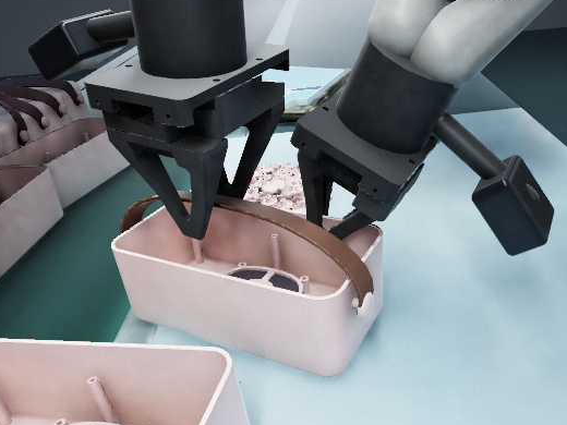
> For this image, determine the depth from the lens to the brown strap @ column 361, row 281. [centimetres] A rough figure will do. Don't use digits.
twenty-nine centimetres
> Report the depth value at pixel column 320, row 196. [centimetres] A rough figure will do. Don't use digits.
thirty-five centimetres
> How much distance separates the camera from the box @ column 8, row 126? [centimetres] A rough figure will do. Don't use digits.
seventy centimetres
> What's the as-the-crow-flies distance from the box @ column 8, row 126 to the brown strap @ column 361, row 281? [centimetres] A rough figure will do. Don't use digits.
fifty-nine centimetres
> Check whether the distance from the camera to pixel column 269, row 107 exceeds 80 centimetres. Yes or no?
no
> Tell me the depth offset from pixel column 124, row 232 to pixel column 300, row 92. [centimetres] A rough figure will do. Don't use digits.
forty-two centimetres
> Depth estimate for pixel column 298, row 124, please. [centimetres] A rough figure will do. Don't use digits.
twenty-eight centimetres
